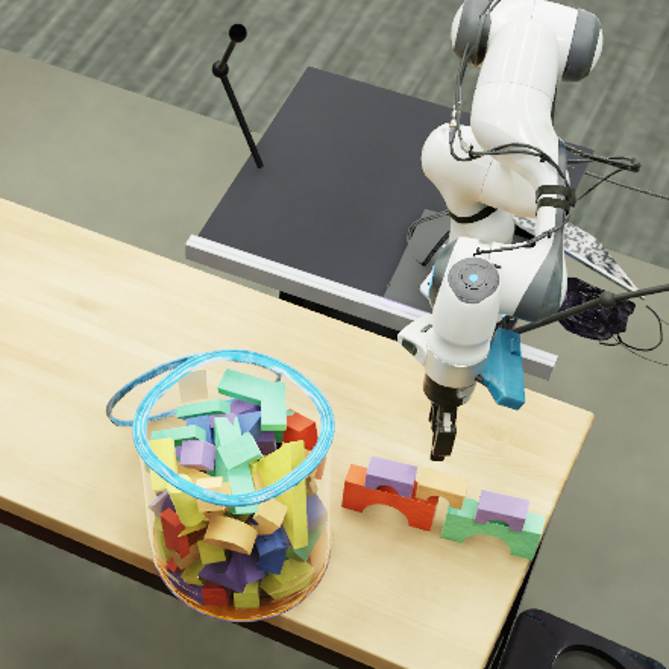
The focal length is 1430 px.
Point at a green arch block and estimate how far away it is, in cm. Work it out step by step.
Location: (461, 530)
Opposite edges: (446, 516), (539, 538)
Size in the image = sqrt((539 - 446)**2 + (538 - 516)**2) = 96 px
Actual size ~ 14.8 cm
Distance from the camera = focal length * actual size / size in the image = 1430 * 14.8 / 96 = 220.5 cm
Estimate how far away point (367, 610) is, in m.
2.216
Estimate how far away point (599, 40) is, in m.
2.077
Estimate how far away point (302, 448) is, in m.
2.109
